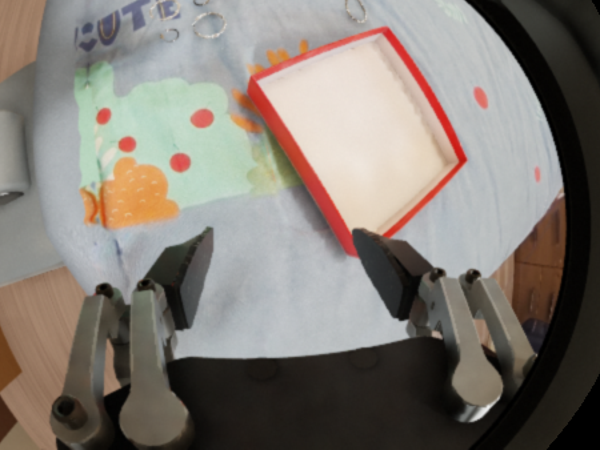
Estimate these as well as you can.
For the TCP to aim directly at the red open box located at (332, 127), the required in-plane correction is 64 mm to the right and 54 mm up.
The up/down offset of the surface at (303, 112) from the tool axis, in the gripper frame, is 68 mm up.
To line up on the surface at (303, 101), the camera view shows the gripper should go up.
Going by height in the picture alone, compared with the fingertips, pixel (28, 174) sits higher.
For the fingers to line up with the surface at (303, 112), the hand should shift 32 mm to the right.
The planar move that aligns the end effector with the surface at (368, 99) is 116 mm to the right and 90 mm up.
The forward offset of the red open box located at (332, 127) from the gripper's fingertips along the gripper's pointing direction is 156 mm.
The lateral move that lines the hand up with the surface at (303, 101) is 32 mm to the right.
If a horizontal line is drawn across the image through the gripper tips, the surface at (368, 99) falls above it.
